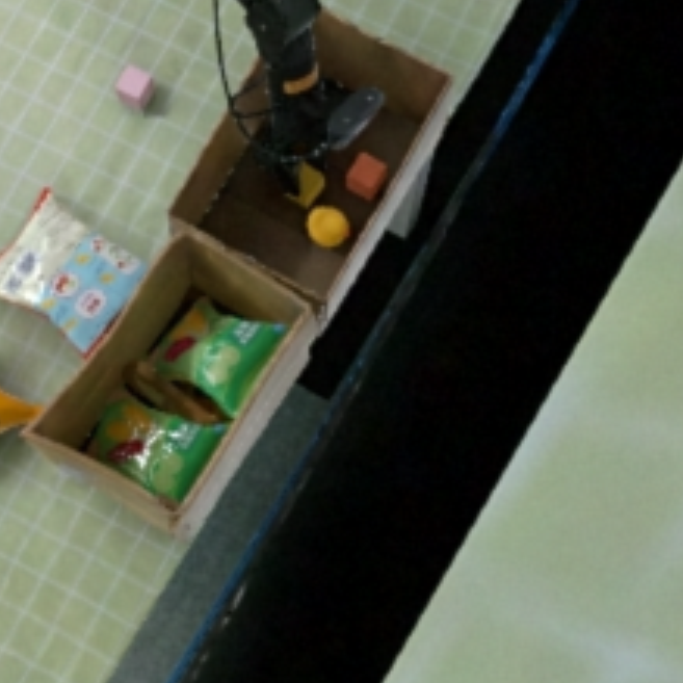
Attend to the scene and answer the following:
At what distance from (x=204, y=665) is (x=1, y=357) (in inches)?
32.57

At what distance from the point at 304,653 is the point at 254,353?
0.893 meters

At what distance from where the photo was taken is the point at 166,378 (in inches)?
57.43

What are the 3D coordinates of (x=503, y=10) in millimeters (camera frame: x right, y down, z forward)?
(200, -412, 1652)

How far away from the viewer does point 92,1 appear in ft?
5.410

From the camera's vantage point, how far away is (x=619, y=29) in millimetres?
2468

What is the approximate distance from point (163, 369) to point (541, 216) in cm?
111.2

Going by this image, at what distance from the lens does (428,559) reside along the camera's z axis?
217.4 centimetres

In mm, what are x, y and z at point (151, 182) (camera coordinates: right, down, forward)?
(-240, -197, 1580)

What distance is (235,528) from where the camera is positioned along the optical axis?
218.0cm

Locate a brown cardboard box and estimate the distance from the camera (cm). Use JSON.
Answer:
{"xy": [169, 285], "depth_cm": 145.4}

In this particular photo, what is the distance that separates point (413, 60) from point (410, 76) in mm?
36

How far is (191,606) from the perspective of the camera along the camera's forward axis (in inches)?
84.18

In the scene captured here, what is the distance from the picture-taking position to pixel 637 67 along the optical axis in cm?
244.8

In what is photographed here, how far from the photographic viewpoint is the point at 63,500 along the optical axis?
1.464m
